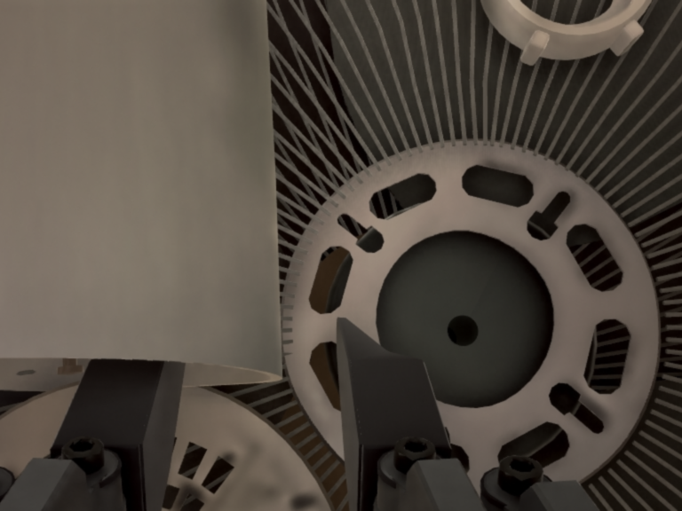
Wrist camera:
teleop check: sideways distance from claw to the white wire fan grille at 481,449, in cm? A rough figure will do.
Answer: 5 centimeters right
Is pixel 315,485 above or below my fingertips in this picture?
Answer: Below
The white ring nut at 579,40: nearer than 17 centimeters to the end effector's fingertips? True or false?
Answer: True
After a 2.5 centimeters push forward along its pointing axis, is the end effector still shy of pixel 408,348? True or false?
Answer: True
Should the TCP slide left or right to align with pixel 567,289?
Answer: Right
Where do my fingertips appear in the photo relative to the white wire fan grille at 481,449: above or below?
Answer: Above
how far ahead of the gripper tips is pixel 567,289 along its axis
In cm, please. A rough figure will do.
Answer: Roughly 4 centimeters
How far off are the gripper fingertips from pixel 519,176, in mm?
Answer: Roughly 101 millimeters
